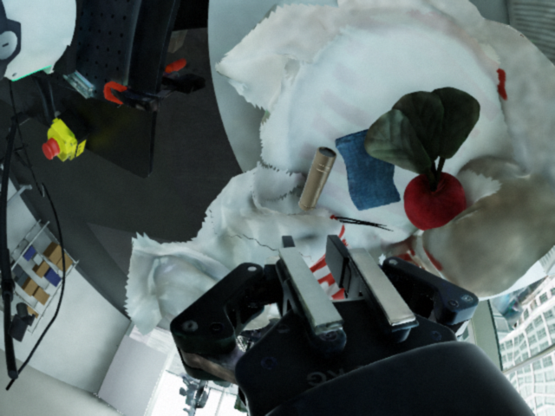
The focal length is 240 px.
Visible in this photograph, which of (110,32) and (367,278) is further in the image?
(110,32)

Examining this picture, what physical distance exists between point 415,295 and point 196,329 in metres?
0.10

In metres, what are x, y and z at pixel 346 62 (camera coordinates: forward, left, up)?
(0.222, -0.076, 0.159)

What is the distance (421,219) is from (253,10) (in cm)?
30.2

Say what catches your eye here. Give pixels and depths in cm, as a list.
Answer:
- small torch (313, 195): 32.1 cm
- stop switch (63, 139): 30.5 cm

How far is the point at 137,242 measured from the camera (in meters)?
0.21

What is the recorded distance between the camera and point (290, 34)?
0.15 m

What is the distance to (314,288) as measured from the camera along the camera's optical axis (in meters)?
0.09

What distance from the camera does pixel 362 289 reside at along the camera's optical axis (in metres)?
0.10

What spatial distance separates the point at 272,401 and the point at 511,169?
341 mm

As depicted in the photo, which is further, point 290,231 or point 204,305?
point 290,231

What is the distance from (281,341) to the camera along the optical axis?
73 millimetres

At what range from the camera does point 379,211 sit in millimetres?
345

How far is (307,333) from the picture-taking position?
0.229 feet

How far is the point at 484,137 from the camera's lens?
0.22 metres

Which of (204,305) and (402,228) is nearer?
(204,305)

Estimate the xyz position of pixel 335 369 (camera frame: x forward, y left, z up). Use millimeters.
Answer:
(60, -18, -49)

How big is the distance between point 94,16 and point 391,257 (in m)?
0.44
